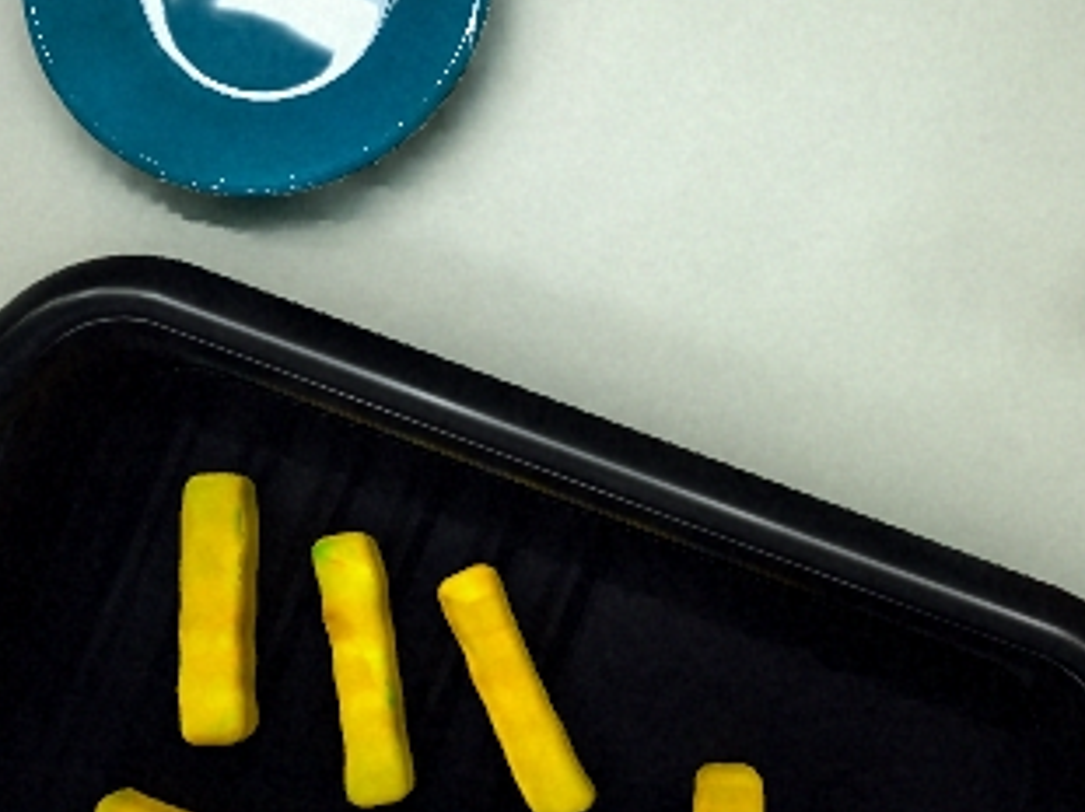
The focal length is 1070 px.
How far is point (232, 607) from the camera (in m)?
0.21
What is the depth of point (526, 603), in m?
0.22
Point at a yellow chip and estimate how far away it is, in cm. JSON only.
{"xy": [351, 596], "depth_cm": 21.0}
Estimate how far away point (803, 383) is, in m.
0.23
